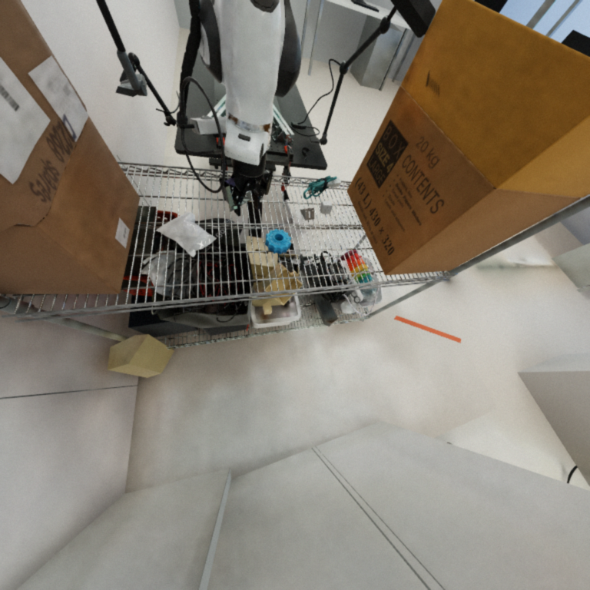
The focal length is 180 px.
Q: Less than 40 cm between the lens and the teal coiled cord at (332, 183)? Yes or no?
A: No.
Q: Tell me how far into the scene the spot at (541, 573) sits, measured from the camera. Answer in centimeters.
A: 30.8
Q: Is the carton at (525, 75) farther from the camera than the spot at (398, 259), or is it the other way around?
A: spot at (398, 259)
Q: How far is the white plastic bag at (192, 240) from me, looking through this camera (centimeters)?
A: 51.9
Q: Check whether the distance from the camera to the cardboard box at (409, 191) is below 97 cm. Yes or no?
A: Yes.
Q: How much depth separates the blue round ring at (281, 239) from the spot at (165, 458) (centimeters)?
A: 24.9
